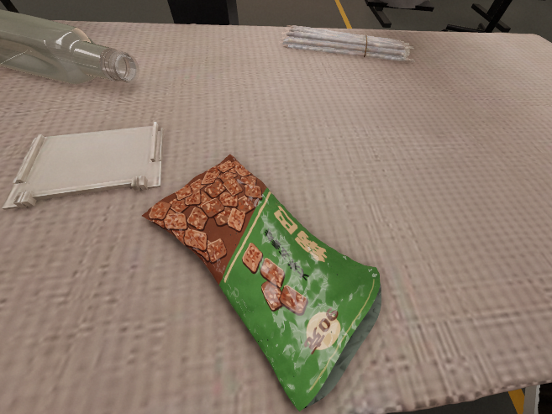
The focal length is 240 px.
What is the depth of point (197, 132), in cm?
30.8
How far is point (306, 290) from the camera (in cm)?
19.3
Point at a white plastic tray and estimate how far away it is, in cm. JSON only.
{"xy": [92, 172], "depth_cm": 25.8}
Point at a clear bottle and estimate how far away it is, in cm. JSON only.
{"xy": [60, 42], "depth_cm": 30.0}
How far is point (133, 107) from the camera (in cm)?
32.4
